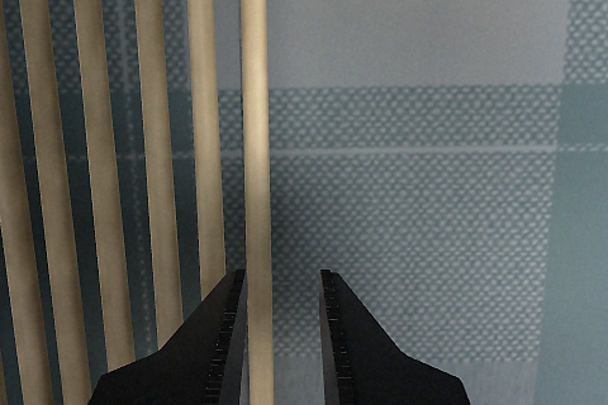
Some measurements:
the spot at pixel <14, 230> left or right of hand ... left
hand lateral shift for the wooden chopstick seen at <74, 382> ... 5 centimeters to the left
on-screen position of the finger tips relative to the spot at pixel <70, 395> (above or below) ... above
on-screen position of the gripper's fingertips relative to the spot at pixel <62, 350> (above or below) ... above
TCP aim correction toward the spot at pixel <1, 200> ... 6 centimeters to the left, then 1 centimeter up
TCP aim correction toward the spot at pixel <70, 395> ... 5 centimeters to the left, then 4 centimeters down
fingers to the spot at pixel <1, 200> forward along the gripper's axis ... 2 centimeters
